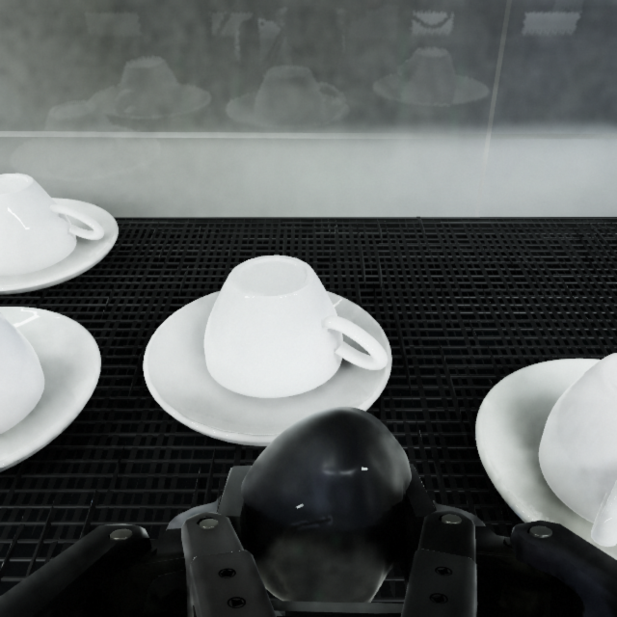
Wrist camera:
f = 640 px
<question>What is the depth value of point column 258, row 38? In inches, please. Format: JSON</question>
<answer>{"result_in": 16.1}</answer>
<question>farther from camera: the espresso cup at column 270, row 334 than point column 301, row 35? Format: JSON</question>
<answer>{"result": false}</answer>
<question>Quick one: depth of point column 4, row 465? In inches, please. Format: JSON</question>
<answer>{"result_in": 10.0}</answer>
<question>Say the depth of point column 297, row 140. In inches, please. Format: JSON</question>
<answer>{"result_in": 17.6}</answer>
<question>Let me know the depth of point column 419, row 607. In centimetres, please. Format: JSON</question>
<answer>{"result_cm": 10.8}</answer>
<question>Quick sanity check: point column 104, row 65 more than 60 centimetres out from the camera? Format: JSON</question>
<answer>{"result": false}</answer>
